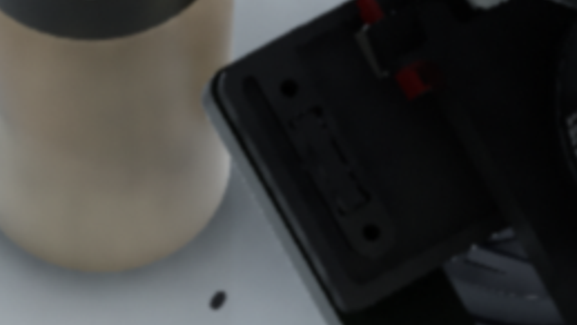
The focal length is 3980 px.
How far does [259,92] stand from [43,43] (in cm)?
8.2

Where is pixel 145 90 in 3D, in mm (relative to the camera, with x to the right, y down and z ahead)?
(-29, -15, 798)

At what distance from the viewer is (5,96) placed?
2.656 ft

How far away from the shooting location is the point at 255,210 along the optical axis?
876mm

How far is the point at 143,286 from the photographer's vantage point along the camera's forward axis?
0.866 meters

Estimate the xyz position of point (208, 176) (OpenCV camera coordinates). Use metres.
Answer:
(-0.017, 0.003, 0.852)

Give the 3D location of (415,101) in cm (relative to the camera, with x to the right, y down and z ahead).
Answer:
(2.3, -1.1, 72.4)

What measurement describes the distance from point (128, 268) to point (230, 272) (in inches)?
0.89

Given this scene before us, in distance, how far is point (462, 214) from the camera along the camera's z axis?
72.2cm

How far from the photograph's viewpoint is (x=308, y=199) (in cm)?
71.7

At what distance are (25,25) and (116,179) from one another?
0.193 ft

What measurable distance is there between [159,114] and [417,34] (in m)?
0.111

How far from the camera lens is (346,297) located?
713 millimetres

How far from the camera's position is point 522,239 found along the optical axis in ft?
2.334

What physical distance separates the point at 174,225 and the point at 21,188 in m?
0.037

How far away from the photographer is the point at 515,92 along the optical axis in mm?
708

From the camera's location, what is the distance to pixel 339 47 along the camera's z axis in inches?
28.47
